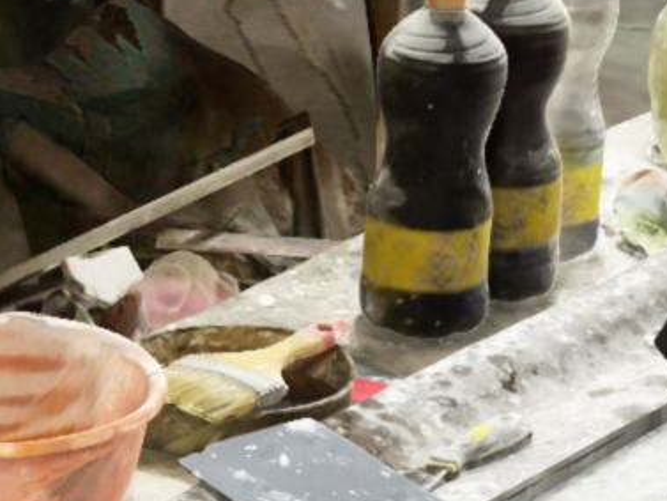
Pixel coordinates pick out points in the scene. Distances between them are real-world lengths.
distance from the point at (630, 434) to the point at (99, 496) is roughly 0.57 metres
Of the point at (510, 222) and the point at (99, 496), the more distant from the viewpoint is the point at (510, 222).
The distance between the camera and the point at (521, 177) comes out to 3.14 metres.
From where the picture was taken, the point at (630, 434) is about 2.90 metres away.
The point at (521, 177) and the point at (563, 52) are 0.11 metres apart.
